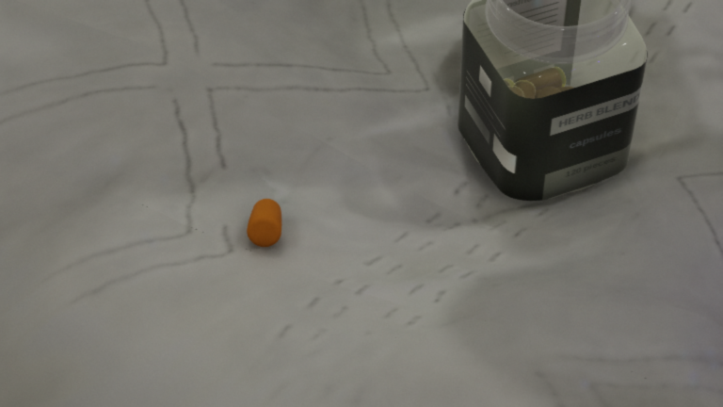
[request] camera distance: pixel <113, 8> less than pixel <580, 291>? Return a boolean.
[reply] false
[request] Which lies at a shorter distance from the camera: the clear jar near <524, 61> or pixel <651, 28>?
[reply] Pretty sure it's the clear jar near <524, 61>.
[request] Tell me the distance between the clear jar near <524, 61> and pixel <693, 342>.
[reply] Estimated: 146 mm.
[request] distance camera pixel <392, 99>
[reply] Maybe 748 mm.
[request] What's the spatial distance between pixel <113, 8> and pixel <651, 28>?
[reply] About 294 mm, straight-line.
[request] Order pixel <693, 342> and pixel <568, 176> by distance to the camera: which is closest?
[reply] The closer one is pixel <693, 342>.
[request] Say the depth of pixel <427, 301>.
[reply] The depth is 619 mm.
